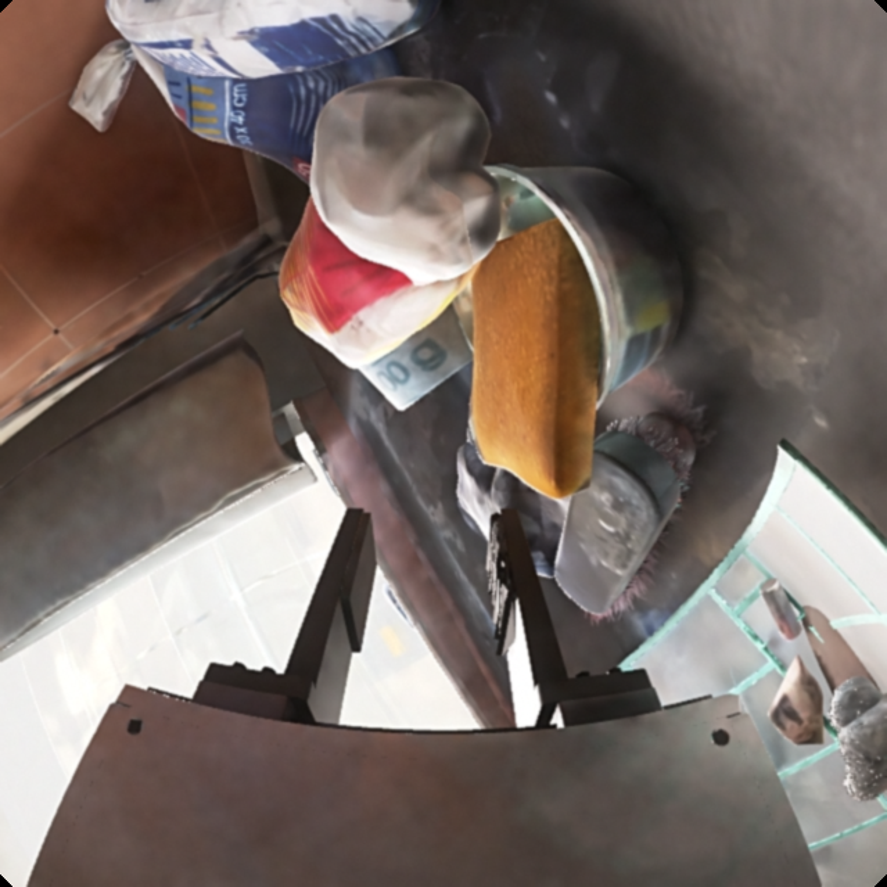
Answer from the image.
(1) Which way should you move, and how far in each direction, so you point directly at the spot at pixel 604,437?
Solution: 8cm to the right / 2cm up
(2) To get the tool pointing straight at the spot at pixel 282,108, which way do I go and by how much?
Solution: 12cm to the left / 23cm up
(3) left or right of the jaws: the grey scrub brush at 603,535
Solution: right
(4) Need the left-right offset of the spot at pixel 578,211 wrt the fingertips.
Solution: 5cm to the right
(5) gripper cam: up or down to line up with the spot at pixel 578,211?
Solution: up
(6) How far does the hand have to reach forward to get level with the grey scrub brush at 603,535?
Solution: 5cm
